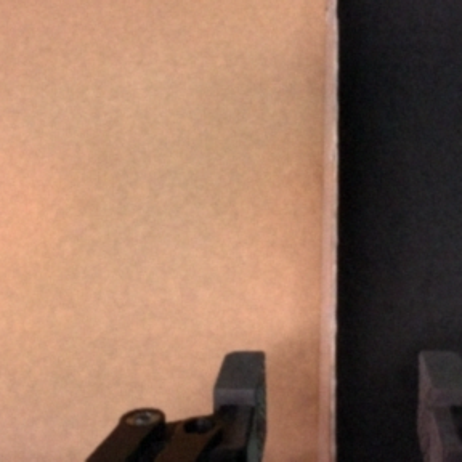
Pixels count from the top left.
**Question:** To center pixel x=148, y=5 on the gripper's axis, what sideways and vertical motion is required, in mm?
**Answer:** 60 mm left / 81 mm up

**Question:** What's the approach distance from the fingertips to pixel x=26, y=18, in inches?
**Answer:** ~4.3 in

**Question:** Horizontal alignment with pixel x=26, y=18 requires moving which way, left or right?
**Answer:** left

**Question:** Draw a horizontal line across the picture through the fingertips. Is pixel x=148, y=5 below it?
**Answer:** no

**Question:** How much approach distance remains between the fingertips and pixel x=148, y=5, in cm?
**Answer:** ~11.2 cm

